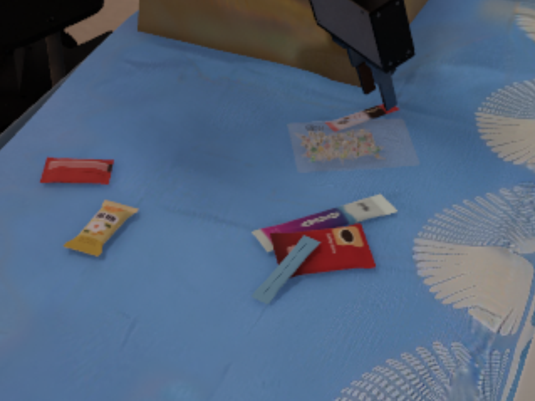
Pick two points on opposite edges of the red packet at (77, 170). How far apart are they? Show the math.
Physical size ≈ 7.2 cm
Edges: (43, 169), (110, 171)
Size in pixels = sqrt((110 - 43)^2 + (171 - 169)^2) = 67 px
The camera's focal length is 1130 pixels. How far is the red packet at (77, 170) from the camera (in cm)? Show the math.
Depth = focal length * physical size / size in pixels = 1130 * 7.2 / 67 = 121.4 cm
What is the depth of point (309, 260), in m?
1.16
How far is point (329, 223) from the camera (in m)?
1.22
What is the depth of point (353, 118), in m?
1.39
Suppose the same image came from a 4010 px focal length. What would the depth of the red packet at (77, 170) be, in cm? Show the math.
Depth = focal length * physical size / size in pixels = 4010 * 7.2 / 67 = 430.9 cm
